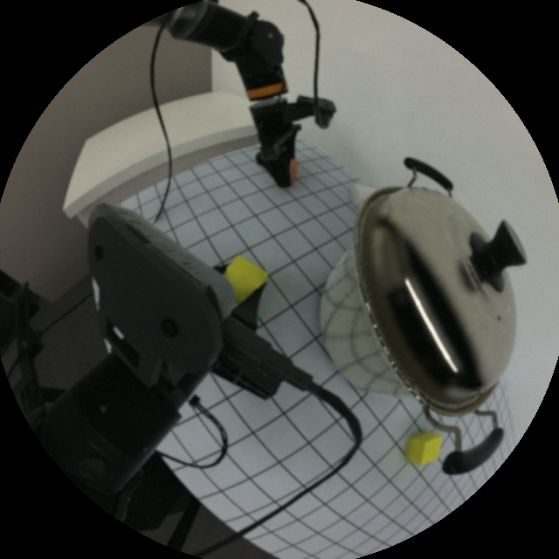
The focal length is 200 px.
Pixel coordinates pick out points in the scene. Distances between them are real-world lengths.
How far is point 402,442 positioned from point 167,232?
1.421 feet

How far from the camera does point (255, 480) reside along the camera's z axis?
0.440 feet

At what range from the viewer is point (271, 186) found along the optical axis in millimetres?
315

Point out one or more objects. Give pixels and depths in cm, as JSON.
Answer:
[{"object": "silver pot", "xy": [371, 363], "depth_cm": 12.7}, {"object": "yellow block", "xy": [428, 443], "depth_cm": 13.2}]

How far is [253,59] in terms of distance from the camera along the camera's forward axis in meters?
0.13

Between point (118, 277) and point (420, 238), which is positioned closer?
point (118, 277)

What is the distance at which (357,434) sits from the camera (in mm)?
61

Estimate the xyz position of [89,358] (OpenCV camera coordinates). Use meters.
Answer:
(-1.101, 0.458, 0.715)

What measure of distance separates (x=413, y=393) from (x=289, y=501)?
0.10 metres

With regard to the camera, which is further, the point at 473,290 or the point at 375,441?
the point at 375,441

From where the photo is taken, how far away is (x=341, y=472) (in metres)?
0.14

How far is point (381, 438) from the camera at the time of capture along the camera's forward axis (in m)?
0.17

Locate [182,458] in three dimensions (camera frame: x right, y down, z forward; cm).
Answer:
(-10.4, 19.3, 13.4)

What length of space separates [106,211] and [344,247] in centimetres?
27.4

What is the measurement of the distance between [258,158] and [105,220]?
0.797 ft

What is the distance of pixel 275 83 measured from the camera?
0.16m

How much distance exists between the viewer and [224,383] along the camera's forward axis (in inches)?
7.16
